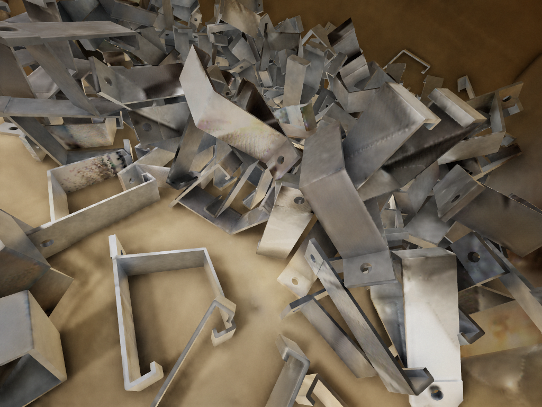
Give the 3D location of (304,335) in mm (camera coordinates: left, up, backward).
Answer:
(-17, -68, -107)

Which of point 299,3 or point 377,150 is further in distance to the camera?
point 299,3

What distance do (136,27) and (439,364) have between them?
1.162 feet

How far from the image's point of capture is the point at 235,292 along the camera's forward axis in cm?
11.3

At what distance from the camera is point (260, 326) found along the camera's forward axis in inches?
4.12

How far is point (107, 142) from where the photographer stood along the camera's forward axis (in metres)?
0.17

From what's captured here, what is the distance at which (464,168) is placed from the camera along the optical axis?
0.13 meters

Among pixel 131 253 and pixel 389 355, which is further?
pixel 131 253

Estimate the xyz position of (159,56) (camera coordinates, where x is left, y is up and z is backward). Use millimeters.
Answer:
(120, 157, -220)

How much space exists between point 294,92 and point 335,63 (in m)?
0.04

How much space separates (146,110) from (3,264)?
0.276ft

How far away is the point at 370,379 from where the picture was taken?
3.94 inches

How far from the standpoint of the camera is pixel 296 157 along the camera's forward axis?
0.10 m

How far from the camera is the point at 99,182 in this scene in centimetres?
14.1

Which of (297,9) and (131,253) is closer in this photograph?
(131,253)

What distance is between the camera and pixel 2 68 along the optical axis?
0.384 ft

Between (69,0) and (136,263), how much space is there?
270mm
